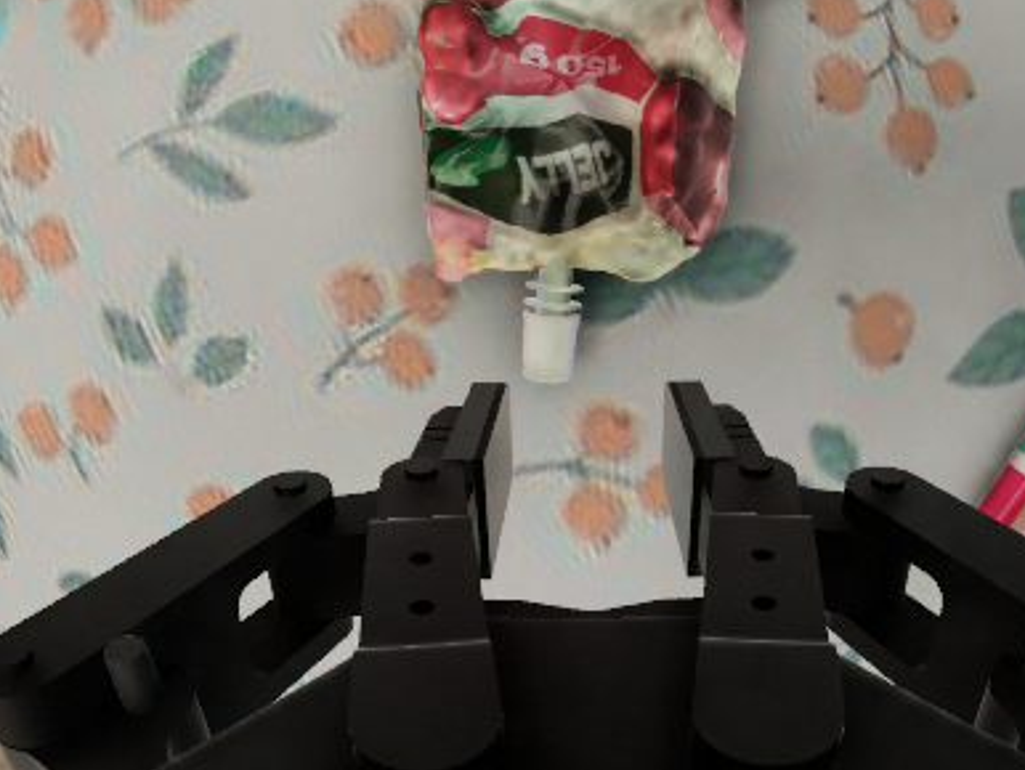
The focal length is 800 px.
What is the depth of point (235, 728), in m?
0.06
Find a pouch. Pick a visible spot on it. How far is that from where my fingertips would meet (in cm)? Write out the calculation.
Where the fingertips would meet: pixel (587, 441), depth ≈ 15.0 cm
Pouch: pixel (590, 144), depth ≈ 22.1 cm
Ahead = object depth - fingertip depth = 22.1 - 15.0 = 7.1 cm
Right of the fingertips ≈ 0.1 cm
Down from the fingertips ≈ -6.9 cm
Straight-line distance = √(ahead² + right² + down²) = √(7.1² + 0.1² + (-6.9)²) = 9.9 cm
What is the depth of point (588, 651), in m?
0.07
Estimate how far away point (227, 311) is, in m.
0.25
